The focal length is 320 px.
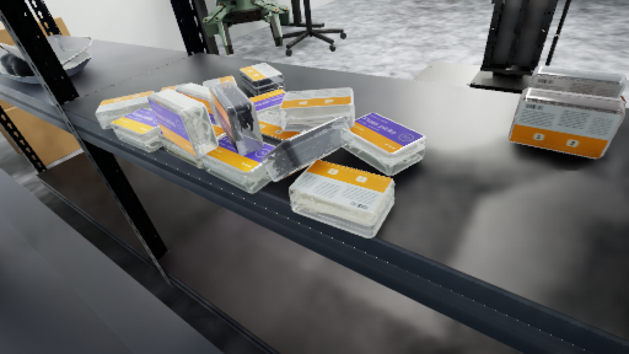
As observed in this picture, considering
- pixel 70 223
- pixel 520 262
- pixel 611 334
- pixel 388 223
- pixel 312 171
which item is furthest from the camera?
pixel 70 223

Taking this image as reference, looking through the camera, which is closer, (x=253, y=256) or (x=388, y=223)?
(x=388, y=223)

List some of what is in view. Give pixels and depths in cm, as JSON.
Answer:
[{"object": "floss pick box", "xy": [321, 198], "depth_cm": 28.2}]

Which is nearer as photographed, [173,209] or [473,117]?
[473,117]

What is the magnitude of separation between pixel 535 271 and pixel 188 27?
33.74 inches

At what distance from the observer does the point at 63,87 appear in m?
0.623

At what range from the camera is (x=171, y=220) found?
1051 mm

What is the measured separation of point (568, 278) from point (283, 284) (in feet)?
2.178

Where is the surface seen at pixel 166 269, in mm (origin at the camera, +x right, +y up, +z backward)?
(-408, -256, -883)

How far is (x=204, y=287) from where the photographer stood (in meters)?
0.826

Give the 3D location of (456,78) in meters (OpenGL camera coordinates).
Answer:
(0.461, 0.322, -1.042)

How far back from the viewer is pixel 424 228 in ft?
0.923

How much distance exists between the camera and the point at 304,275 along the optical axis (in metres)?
0.821

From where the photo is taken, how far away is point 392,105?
0.479 m

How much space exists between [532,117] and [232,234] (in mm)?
822

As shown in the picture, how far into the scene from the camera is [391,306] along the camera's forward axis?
731 millimetres

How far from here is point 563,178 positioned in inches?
12.32

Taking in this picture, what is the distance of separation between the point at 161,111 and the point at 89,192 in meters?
1.123
